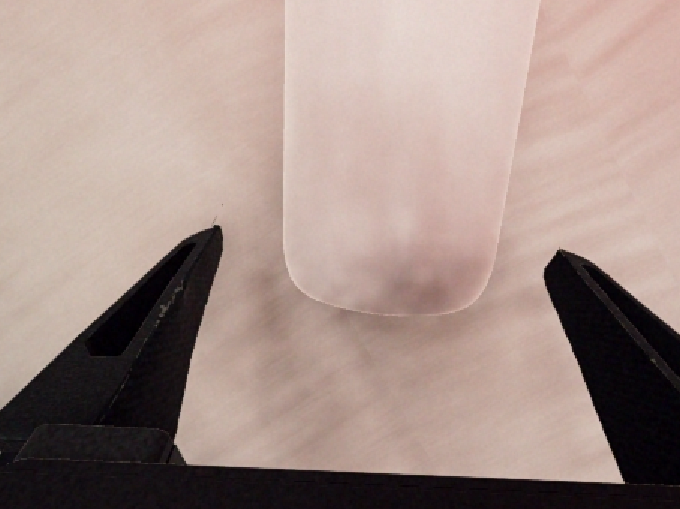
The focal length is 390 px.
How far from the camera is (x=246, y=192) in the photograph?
0.539ft

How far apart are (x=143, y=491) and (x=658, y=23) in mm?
220

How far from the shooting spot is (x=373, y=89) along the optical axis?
0.293ft

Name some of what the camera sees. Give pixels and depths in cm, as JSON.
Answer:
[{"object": "cup", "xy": [364, 135], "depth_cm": 9.2}]

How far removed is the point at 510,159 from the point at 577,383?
119 mm

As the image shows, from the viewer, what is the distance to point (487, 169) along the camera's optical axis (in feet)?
0.32

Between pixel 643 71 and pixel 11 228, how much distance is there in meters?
0.27

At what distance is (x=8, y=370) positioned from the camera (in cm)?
17.7

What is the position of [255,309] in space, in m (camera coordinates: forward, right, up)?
(0.170, -0.036, -0.023)

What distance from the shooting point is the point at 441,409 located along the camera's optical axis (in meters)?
0.17

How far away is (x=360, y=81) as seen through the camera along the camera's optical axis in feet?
0.29

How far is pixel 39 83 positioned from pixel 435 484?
0.20 m

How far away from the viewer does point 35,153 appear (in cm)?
16.6

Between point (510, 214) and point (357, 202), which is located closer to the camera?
point (357, 202)

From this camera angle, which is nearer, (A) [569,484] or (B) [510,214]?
(A) [569,484]

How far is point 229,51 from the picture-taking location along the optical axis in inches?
6.22

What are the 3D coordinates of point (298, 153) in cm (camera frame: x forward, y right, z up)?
(10.5, -1.1, 2.7)

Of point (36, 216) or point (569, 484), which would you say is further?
point (36, 216)
